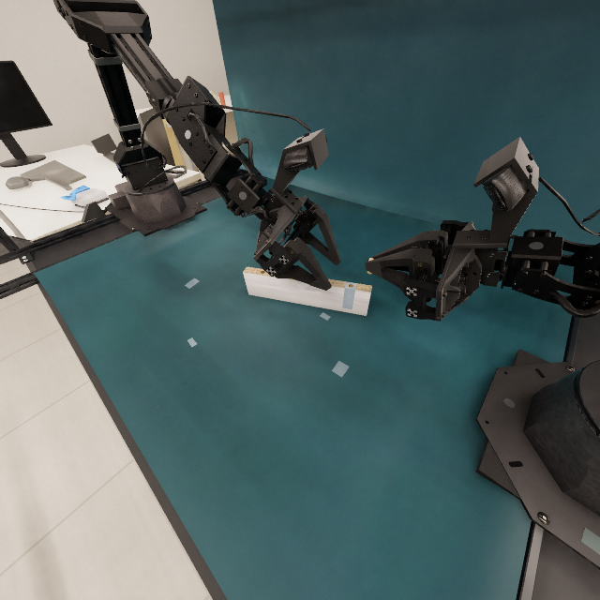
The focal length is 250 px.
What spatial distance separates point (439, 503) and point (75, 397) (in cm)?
148.1

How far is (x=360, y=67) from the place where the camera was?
22.07 inches

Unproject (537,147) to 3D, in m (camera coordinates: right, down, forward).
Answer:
(0.423, -0.271, 0.451)

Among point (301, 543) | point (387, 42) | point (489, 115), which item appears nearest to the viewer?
point (301, 543)

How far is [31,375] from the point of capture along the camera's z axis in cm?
123.9

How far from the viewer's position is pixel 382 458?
0.279 meters

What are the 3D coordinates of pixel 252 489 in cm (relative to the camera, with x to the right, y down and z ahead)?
(-4.9, 19.9, 26.5)

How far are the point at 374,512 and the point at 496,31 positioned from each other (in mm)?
709

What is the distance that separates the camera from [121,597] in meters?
0.705

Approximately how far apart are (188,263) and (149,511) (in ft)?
2.830

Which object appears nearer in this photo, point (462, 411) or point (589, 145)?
point (462, 411)

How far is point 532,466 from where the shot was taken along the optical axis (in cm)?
24.7

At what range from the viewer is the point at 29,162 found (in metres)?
1.323

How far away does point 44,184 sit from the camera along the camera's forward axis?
1.077m

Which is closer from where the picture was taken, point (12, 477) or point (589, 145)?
point (589, 145)

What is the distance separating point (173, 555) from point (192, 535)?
2.622 feet

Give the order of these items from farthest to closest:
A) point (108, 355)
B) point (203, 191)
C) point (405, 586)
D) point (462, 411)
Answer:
point (203, 191) → point (108, 355) → point (462, 411) → point (405, 586)

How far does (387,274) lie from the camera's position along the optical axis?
33.5 cm

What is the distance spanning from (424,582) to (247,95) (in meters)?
1.085

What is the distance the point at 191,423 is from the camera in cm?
31.7

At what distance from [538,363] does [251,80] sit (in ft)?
3.173

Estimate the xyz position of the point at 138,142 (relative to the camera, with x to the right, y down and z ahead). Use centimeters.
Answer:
(-37.1, -36.2, 58.1)

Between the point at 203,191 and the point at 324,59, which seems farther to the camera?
the point at 203,191
